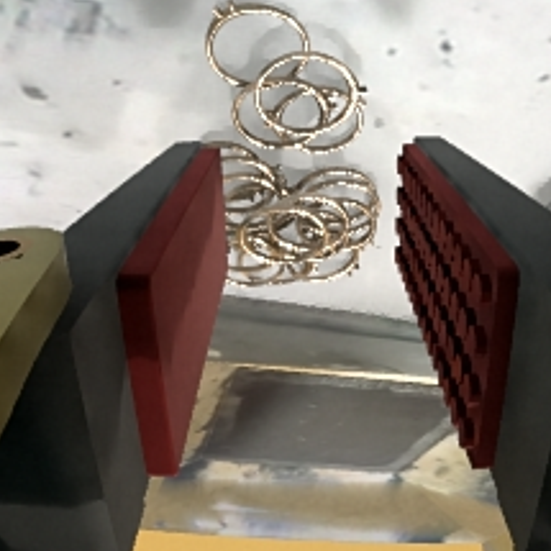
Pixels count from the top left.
Q: Can you tell how far the spot at column 444, row 457 is from the camera? Reply in plain English.
A: Somewhere near 41.5 cm.
Q: Give me the depth of the spot at column 144, row 485. Reply in plain English.
A: About 6.2 cm.
Q: For the spot at column 29, row 395 and the spot at column 470, row 485, which is farther from the camera? Reply in plain English.
A: The more distant is the spot at column 470, row 485.
Q: Checking: how far is the spot at column 526, row 242 from my camera right now? Reply in plain English.
A: Maybe 5.8 cm.
